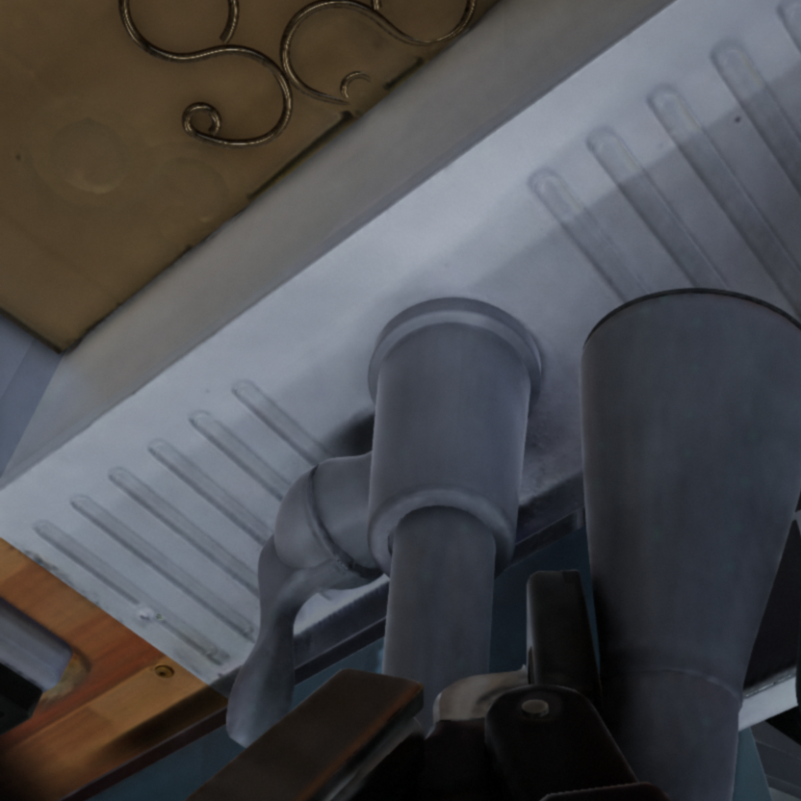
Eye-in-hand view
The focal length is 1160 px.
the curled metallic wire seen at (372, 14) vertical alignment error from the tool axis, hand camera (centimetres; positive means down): -9.9
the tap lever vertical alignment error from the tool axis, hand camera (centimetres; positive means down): 6.4
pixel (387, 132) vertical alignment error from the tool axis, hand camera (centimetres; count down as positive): -6.3
